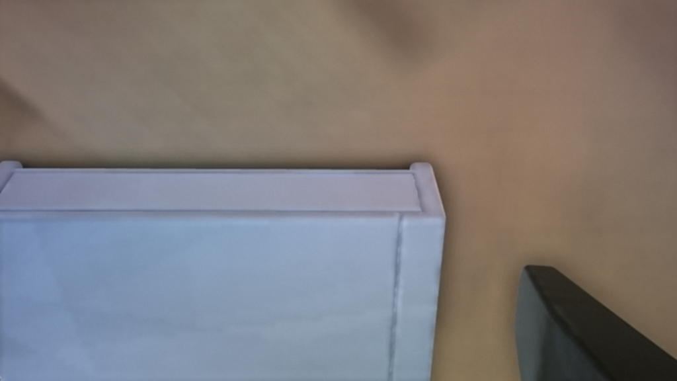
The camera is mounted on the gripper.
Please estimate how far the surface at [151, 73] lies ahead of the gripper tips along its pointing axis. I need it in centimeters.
1.0 centimeters
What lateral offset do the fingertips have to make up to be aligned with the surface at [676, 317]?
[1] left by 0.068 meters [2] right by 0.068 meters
[2]
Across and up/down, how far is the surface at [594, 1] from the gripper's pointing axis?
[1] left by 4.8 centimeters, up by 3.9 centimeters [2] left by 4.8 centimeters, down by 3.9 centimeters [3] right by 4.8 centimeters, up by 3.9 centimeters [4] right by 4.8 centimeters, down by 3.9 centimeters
[3]
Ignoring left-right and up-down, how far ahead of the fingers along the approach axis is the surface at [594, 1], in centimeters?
1.2 centimeters
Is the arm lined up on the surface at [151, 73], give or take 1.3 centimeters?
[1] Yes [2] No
[2]
